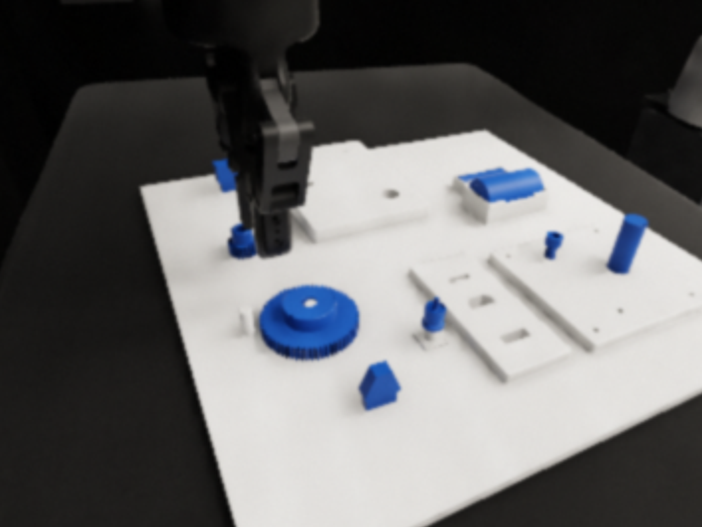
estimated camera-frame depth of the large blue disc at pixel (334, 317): 32.8 centimetres
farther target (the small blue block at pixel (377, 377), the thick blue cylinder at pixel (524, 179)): the thick blue cylinder
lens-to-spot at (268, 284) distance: 37.6 centimetres
